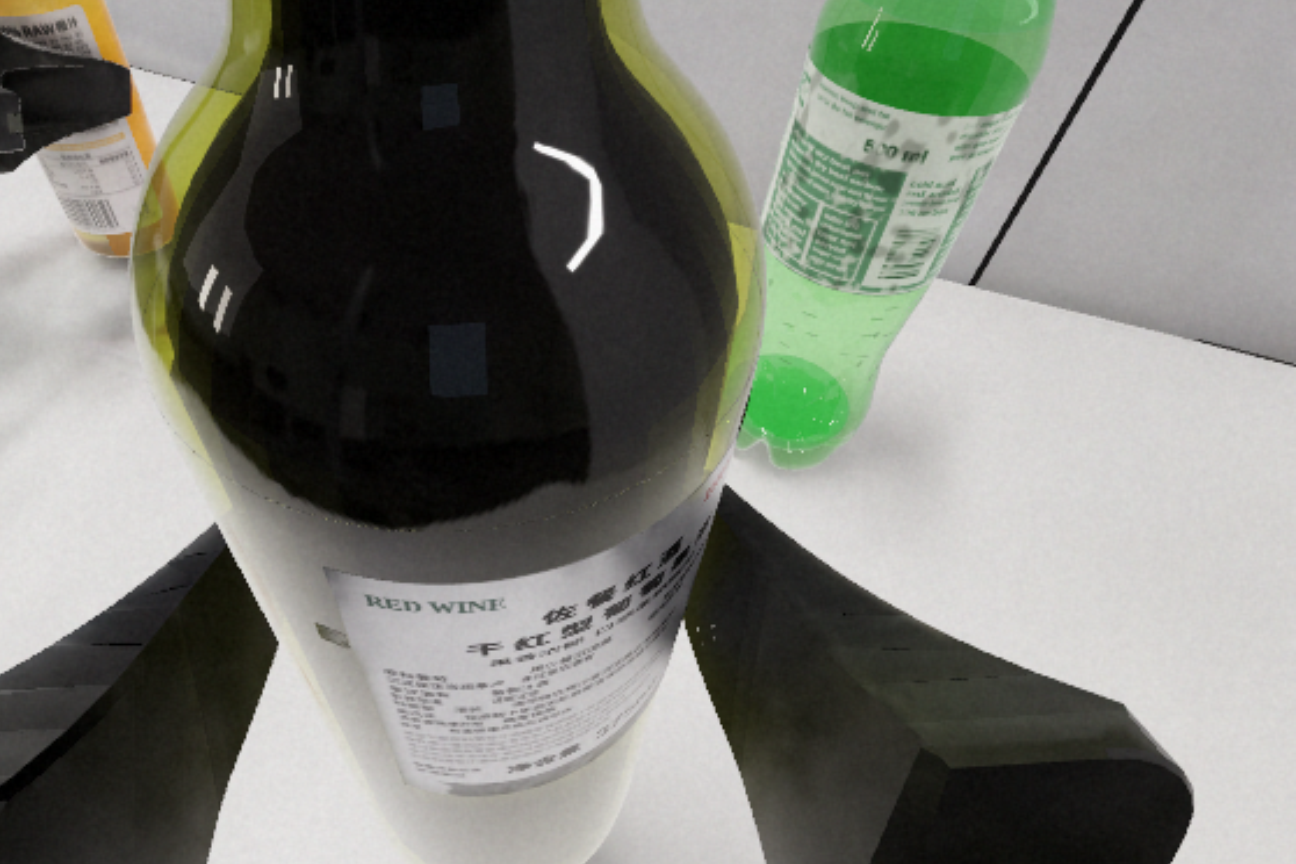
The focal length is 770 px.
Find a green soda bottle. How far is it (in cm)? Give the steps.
Pixel: (839, 193)
Edges: (808, 48), (1003, 145)
Apparent size = √((1003 − 808)² + (145 − 48)²) = 218 px
Real size ≈ 6.0 cm
Depth = focal length × real size / apparent size = 770 × 6.0 / 218 = 21.2 cm
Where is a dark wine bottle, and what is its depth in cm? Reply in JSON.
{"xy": [533, 354], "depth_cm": 5.1}
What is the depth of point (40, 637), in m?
0.261
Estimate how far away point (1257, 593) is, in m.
0.290
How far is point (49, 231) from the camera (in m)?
0.414
